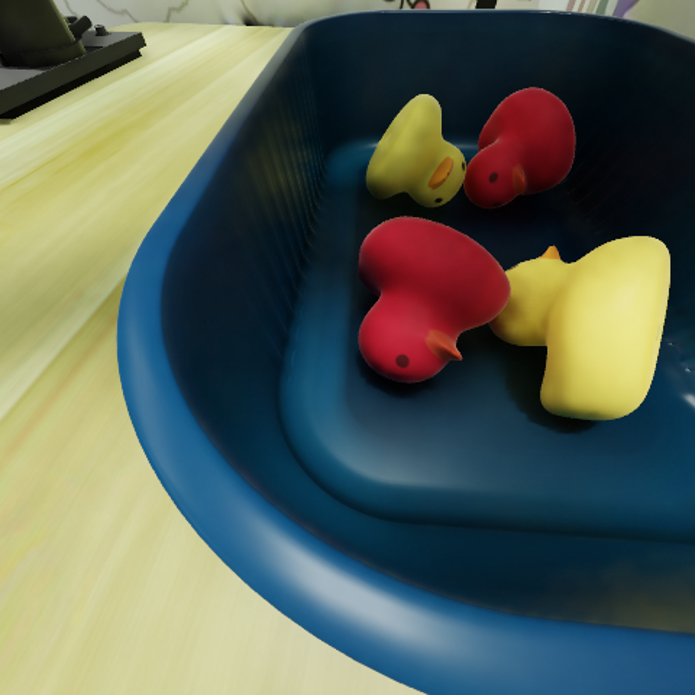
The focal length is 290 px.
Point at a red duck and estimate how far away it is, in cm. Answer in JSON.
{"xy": [432, 301], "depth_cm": 7.4}
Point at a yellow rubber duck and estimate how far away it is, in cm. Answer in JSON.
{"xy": [411, 141], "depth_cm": 12.0}
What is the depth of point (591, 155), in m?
0.14
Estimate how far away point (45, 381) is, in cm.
10.0
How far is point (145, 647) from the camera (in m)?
0.06
